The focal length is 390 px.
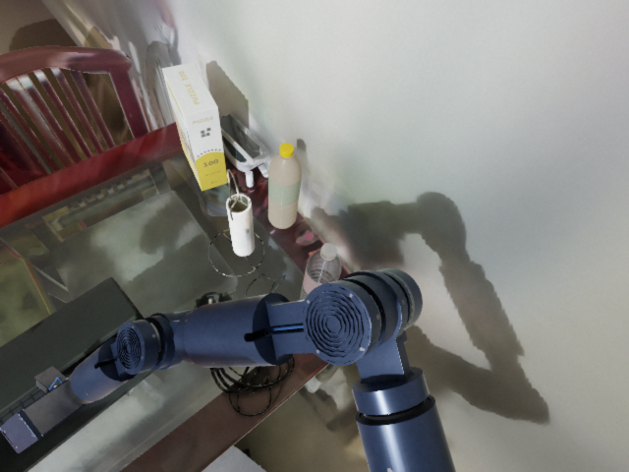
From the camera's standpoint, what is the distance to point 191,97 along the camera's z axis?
84.6cm

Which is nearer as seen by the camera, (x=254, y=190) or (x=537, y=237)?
(x=537, y=237)

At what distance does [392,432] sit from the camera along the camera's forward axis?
0.35 meters

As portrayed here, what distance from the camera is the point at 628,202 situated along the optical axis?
39.7 centimetres

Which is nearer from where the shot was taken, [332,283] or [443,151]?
[332,283]

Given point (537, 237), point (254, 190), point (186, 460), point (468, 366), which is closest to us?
point (537, 237)

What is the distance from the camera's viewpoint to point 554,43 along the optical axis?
1.232 feet

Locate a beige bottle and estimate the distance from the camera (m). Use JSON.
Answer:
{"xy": [280, 196], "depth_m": 0.881}

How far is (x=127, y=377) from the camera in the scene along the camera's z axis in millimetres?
484

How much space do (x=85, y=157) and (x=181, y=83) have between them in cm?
146.6

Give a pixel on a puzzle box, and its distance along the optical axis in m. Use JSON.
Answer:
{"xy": [200, 123], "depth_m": 0.855}

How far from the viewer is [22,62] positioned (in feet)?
2.75

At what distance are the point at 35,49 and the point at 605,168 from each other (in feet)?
3.51

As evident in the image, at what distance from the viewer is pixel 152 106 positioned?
174.1 centimetres

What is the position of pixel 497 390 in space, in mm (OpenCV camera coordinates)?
(361, 305, 759)

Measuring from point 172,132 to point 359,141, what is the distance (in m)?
0.68

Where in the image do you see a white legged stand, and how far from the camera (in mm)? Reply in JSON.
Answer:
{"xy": [232, 142], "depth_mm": 1007}

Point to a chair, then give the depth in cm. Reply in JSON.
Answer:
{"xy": [85, 58], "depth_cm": 90.4}

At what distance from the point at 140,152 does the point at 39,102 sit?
0.25 metres

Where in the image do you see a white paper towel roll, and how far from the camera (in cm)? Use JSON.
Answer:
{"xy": [238, 234], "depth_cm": 85.6}

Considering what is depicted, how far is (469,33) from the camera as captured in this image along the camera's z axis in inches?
17.19

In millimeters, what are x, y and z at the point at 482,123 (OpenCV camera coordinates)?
(210, -141, 482)
